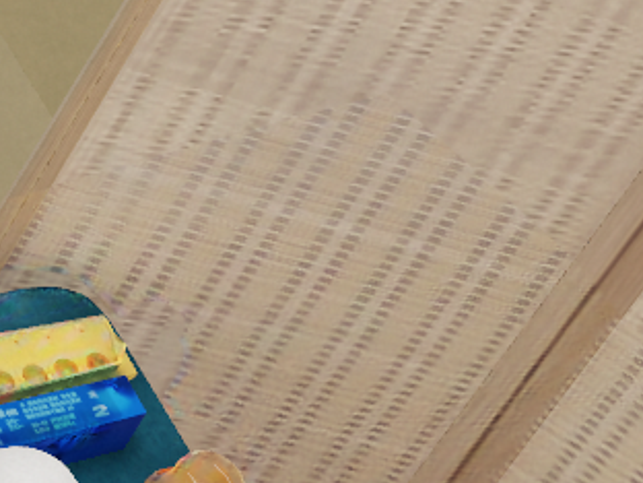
Who's farther from the camera here, the spot at pixel column 77, row 351 or the spot at pixel column 56, row 465?
A) the spot at pixel column 77, row 351 B) the spot at pixel column 56, row 465
A
how far away is the spot at pixel column 34, row 438 from the camera in this shot
A) 4.5 m B) 2.9 m C) 6.9 m D) 10.6 m
A
How far away from the viewer does the spot at pixel column 87, row 374 sit?
A) 8.9 m B) 4.6 m
B
i need the depth for the spot at pixel column 46, row 331
A) 4.6 m B) 10.1 m C) 2.1 m
A
depth of the spot at pixel column 56, row 403
A) 2.1 m B) 20.1 m C) 4.5 m D) 9.5 m
C
what is distance of the spot at pixel column 34, row 333 to the camera
A) 4.6 m B) 1.1 m C) 2.3 m
A
